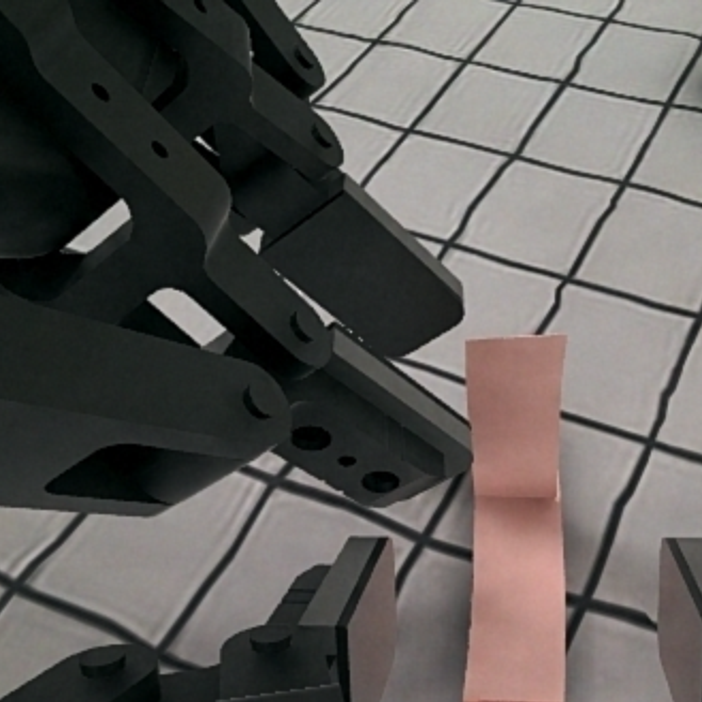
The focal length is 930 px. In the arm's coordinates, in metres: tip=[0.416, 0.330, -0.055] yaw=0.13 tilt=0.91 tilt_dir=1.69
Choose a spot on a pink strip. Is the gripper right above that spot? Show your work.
Pink strip: at (517, 557)
Where the gripper would land: (524, 687)
Offset right in the picture ≈ -0.002 m
Offset up in the picture ≈ 0.032 m
Picture right, in the arm's axes = (cos(yaw), sin(yaw)) = (cos(0.13), sin(0.13)) = (0.992, 0.130)
Picture up, in the arm's axes = (-sin(yaw), cos(yaw)) = (-0.130, 0.992)
Move = offset right * picture right + offset up * picture up = -0.002 * (0.992, 0.130) + 0.032 * (-0.130, 0.992) = (-0.006, 0.031) m
New position = tip + move = (0.416, 0.330) + (-0.006, 0.031) = (0.410, 0.361) m
Length of the move = sqrt((-0.006)^2 + 0.031^2) = 0.032 m
Lined up (within 0.02 m)? 0.032 >= 0.02, so no
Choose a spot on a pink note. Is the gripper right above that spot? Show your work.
Pink note: at (517, 459)
Where the gripper would land: (524, 687)
Offset right in the picture ≈ -0.002 m
Offset up in the picture ≈ 0.048 m
Picture right, in the arm's axes = (cos(yaw), sin(yaw)) = (cos(0.13), sin(0.13)) = (0.992, 0.130)
Picture up, in the arm's axes = (-sin(yaw), cos(yaw)) = (-0.130, 0.992)
Move = offset right * picture right + offset up * picture up = -0.002 * (0.992, 0.130) + 0.048 * (-0.130, 0.992) = (-0.008, 0.047) m
New position = tip + move = (0.416, 0.330) + (-0.008, 0.047) = (0.408, 0.377) m
Length of the move = sqrt((-0.008)^2 + 0.047^2) = 0.048 m
Lined up (within 0.02 m)? 0.048 >= 0.02, so no
